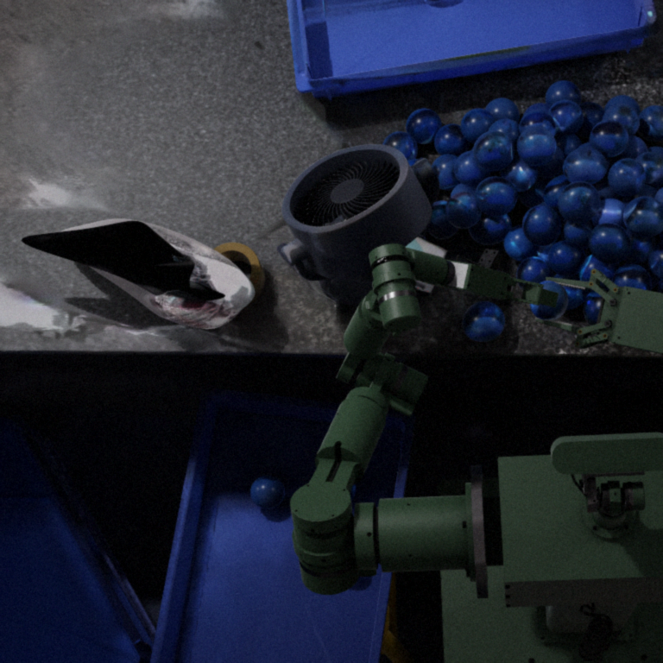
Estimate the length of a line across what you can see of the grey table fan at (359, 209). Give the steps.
True span: about 25.4 cm
Edges: (297, 272), (407, 162)
Span in pixels = sqrt((407 - 297)^2 + (272 - 162)^2) = 156 px
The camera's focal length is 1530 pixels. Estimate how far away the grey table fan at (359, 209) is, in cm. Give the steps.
Depth = focal length * true span / span in pixels = 1530 * 25.4 / 156 = 249.1 cm
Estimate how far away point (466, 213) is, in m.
2.609
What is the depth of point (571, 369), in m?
3.363
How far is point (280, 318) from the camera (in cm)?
269.1
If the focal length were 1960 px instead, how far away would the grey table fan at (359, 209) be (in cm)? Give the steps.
Depth = focal length * true span / span in pixels = 1960 * 25.4 / 156 = 319.1 cm
